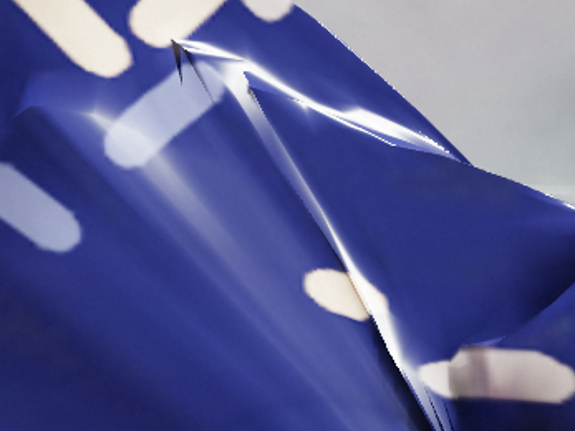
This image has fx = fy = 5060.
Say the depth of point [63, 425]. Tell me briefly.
Measured from the camera, point [63, 425] is 35.1 centimeters away.

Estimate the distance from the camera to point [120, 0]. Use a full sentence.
The distance from the camera to point [120, 0] comes out to 35.7 centimeters.

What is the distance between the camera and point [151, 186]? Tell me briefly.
The distance between the lens and point [151, 186] is 35.1 centimeters.

